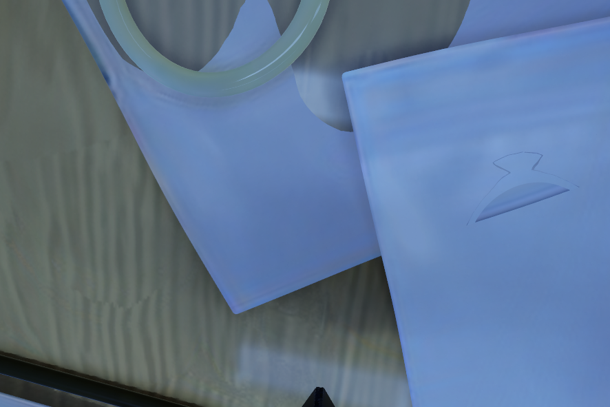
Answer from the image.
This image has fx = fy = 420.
Euclidean distance, fingertips → the black wire storage rack seen at column 87, row 384? Measure in cm. Format: JSON -> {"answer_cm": 10.8}
Moving forward 2 centimetres along where it's aimed, does the hand stay short of the surface at column 133, row 397? Format: JSON -> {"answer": true}
Is the tool tip left of the surface at column 133, row 397? Format: JSON -> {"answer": false}
From the gripper's perspective, how far above or below its aim is the surface at column 133, row 397? Measure in cm. Format: JSON Use signs: + is down. -> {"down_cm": 2.7}
